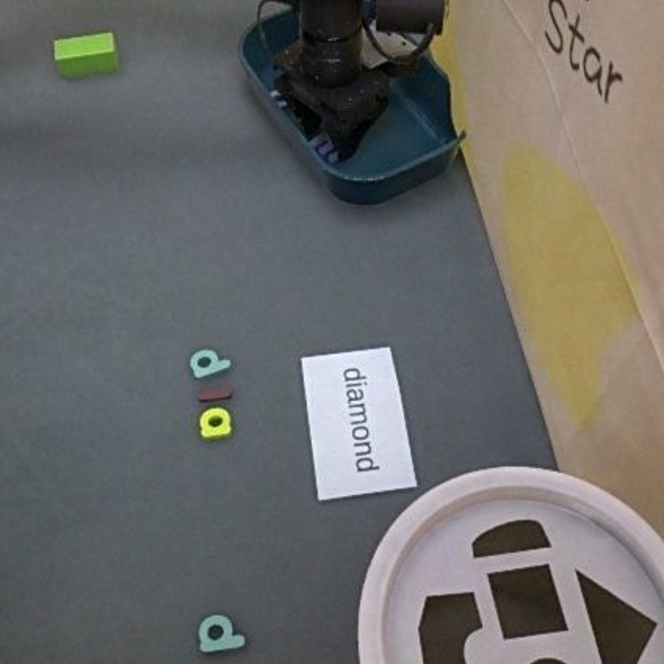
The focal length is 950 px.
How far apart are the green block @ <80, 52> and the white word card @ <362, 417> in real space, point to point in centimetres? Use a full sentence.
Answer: A string stretched from the green block @ <80, 52> to the white word card @ <362, 417> would measure 51.2 cm.
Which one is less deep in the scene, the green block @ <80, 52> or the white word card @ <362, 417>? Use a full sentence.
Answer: Of the green block @ <80, 52> and the white word card @ <362, 417>, nearest the camera position is the white word card.
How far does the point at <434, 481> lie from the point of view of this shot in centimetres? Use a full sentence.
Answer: The depth of the point at <434, 481> is 78.7 cm.
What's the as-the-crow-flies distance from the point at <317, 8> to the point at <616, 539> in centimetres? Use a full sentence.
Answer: The distance of the point at <317, 8> from the point at <616, 539> is about 49.2 cm.
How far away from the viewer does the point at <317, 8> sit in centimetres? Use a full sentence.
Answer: Judging by eye, the point at <317, 8> is 78.5 cm from the camera.
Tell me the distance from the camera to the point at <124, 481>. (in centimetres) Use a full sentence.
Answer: Judging by eye, the point at <124, 481> is 79.5 cm from the camera.
